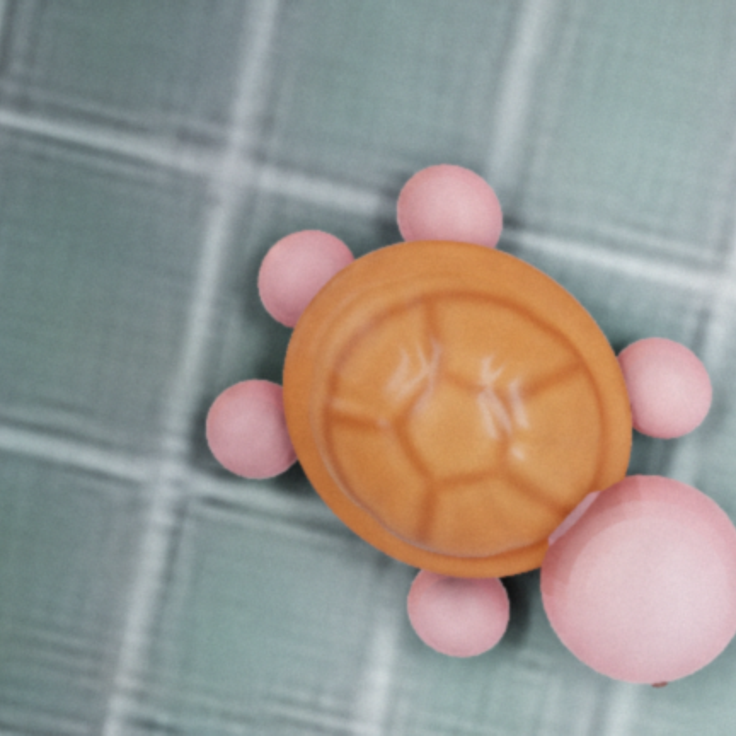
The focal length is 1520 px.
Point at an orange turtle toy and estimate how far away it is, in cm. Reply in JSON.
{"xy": [377, 409], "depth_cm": 20.6}
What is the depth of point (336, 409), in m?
0.209
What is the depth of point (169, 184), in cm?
22.7
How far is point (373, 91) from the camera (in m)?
0.225
